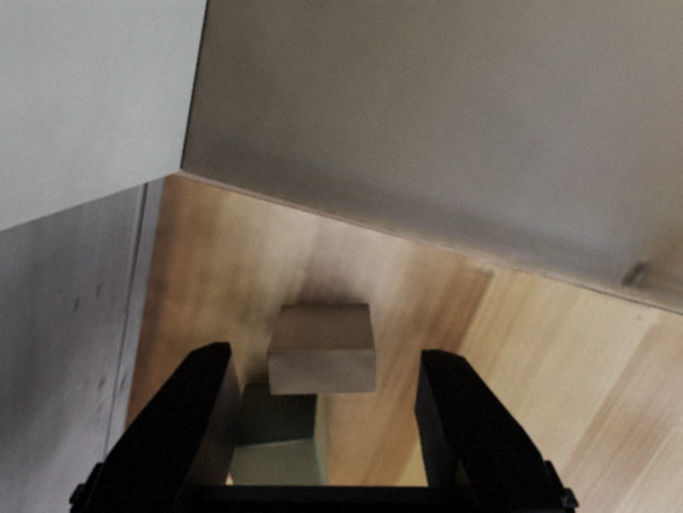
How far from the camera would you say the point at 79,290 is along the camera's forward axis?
0.303 feet

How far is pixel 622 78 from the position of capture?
0.376 feet

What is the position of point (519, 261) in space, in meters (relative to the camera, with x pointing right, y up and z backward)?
(0.058, -0.002, -0.132)

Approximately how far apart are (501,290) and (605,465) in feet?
0.294

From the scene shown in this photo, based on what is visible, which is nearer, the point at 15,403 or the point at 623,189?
the point at 15,403

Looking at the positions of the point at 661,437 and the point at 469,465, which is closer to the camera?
the point at 469,465

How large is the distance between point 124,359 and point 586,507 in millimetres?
187

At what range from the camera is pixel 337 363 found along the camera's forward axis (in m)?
0.110

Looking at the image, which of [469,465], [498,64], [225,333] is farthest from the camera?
[225,333]

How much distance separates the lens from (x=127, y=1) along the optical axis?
0.073m

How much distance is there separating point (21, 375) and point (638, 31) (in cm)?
17.0

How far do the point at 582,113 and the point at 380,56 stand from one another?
0.061 metres

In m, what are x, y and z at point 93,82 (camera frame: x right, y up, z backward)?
(-0.043, 0.030, -0.070)

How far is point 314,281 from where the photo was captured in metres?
0.134

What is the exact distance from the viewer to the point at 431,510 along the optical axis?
3.17 inches

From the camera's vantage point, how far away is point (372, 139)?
0.394 ft

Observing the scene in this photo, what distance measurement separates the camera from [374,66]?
114mm
